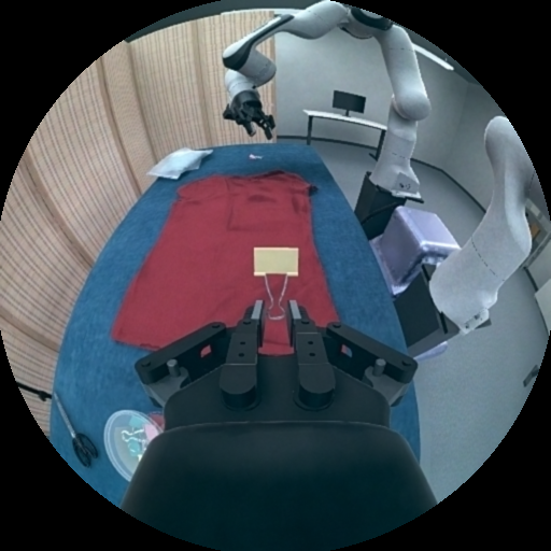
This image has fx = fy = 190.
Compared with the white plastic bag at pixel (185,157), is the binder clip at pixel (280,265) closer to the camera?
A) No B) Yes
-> B) Yes
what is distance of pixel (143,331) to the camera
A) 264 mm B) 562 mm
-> A) 264 mm
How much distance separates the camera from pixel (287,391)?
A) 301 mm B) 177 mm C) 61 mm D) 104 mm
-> C) 61 mm
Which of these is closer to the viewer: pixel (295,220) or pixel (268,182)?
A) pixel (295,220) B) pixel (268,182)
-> A) pixel (295,220)
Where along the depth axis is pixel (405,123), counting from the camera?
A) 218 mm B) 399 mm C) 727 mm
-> B) 399 mm
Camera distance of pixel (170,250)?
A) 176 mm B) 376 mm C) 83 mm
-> B) 376 mm
